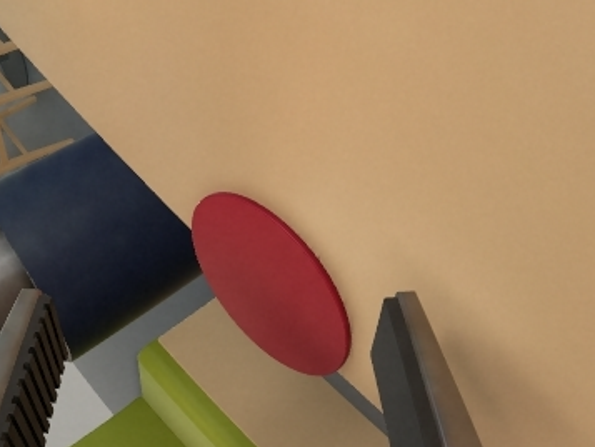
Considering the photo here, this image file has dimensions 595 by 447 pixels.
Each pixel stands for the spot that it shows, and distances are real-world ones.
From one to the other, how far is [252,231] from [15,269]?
27.3 centimetres

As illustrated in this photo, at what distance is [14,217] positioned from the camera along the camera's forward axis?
404mm

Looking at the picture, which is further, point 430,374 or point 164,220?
point 164,220

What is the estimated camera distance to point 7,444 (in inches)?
3.37

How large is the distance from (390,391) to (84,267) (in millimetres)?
358

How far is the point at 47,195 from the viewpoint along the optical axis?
1.389ft

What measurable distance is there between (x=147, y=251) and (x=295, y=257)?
0.284m

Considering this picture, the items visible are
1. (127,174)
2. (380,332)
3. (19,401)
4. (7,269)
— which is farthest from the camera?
(127,174)

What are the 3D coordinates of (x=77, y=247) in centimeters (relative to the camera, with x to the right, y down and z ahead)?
(-17.2, 2.2, 41.9)

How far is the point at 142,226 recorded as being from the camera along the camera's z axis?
453 mm

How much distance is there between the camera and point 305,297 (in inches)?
8.39

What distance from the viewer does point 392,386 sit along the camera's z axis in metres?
0.115

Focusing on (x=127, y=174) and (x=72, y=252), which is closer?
(x=72, y=252)

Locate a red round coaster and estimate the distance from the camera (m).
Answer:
(282, 276), 0.217 m

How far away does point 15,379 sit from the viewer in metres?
0.096

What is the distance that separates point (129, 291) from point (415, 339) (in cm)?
38.2

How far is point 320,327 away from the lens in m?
0.217

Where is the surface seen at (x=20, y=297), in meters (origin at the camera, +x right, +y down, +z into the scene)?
(-0.059, 0.018, 0.112)
